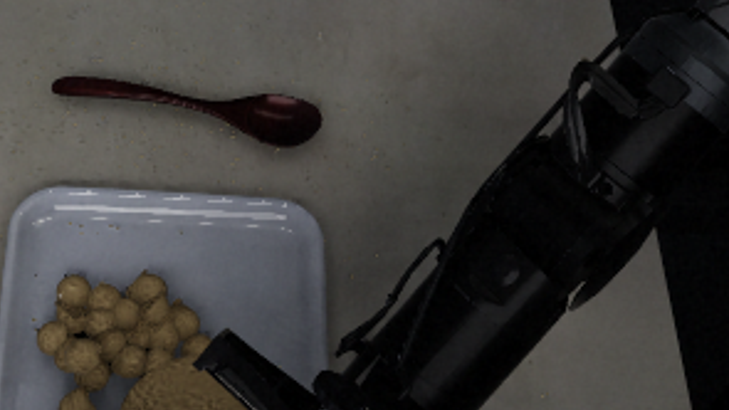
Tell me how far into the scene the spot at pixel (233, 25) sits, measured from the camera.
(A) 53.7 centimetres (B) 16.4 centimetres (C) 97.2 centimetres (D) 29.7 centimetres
(C) 97.2 centimetres
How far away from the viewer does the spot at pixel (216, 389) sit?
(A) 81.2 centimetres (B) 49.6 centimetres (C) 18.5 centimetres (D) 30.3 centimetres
(A) 81.2 centimetres
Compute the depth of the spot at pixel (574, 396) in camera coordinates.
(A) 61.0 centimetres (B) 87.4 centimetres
(B) 87.4 centimetres
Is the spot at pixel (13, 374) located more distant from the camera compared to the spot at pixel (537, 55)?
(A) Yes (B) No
(B) No
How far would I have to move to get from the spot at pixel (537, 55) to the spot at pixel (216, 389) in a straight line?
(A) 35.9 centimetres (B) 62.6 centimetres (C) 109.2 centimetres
(A) 35.9 centimetres
